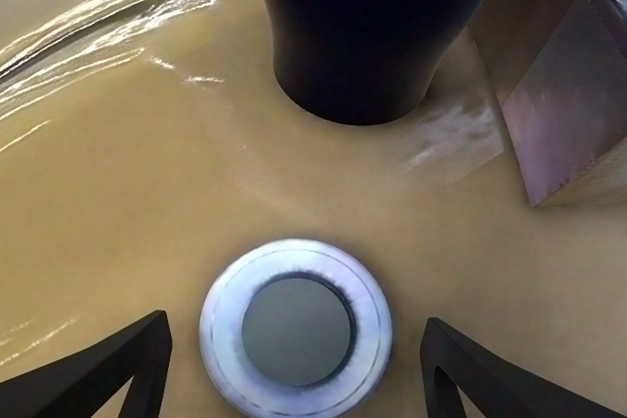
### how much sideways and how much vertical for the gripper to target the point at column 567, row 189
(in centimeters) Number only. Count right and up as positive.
+10, +3

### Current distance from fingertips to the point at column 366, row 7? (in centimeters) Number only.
9

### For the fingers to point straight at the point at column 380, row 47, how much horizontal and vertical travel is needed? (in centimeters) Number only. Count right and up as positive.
+2, +8

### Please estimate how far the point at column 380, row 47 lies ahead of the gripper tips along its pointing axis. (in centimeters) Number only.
3

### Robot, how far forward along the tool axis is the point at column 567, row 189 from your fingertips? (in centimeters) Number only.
4

